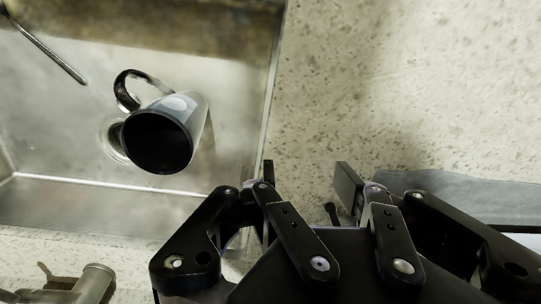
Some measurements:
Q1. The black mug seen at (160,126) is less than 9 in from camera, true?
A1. No

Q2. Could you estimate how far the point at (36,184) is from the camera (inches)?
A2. Close to 17.4 in.

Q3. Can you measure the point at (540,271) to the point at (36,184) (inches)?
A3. 27.1 in

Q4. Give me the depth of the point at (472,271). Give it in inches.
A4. Approximately 4.1 in.

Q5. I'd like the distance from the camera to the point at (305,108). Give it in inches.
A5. 9.9 in, roughly.

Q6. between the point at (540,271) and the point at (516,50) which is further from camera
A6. The point at (516,50) is more distant.

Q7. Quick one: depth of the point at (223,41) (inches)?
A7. The depth is 13.8 in.

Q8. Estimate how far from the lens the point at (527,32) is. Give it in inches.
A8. Maybe 8.9 in.

